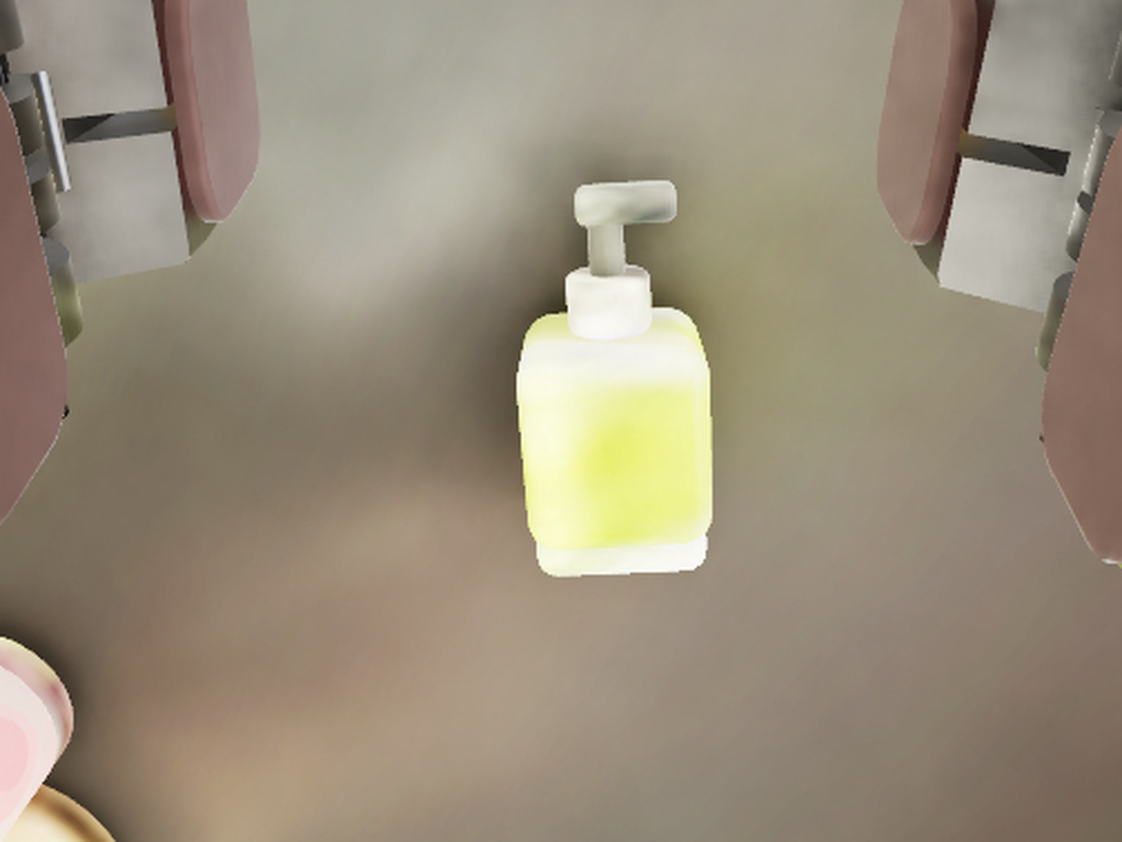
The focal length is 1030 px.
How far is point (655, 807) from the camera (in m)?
0.392
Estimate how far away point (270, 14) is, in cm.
29.7
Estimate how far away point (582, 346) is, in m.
0.286
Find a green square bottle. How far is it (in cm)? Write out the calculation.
Position in the image: (631, 495)
Endpoints: (611, 336), (621, 572)
Span in pixels = √((621 − 611)² + (572 − 336)²) = 236 px
Physical span ≈ 6.9 cm
Distance = focal length × physical span ÷ span in pixels = 1030 × 6.9 ÷ 236 = 30.1 cm
